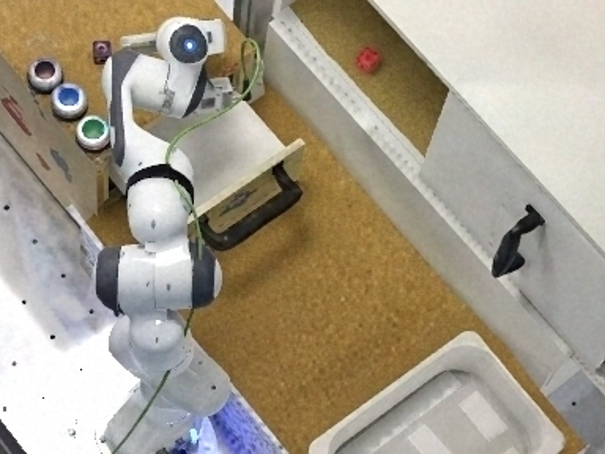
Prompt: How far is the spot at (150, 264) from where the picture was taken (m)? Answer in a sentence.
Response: The depth is 3.02 m.

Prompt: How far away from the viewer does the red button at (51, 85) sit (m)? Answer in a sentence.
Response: It's roughly 3.47 m from the lens.

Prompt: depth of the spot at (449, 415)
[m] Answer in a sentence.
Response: It's about 3.54 m away.

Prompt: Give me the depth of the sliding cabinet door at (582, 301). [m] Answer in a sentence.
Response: It's roughly 3.21 m from the lens.

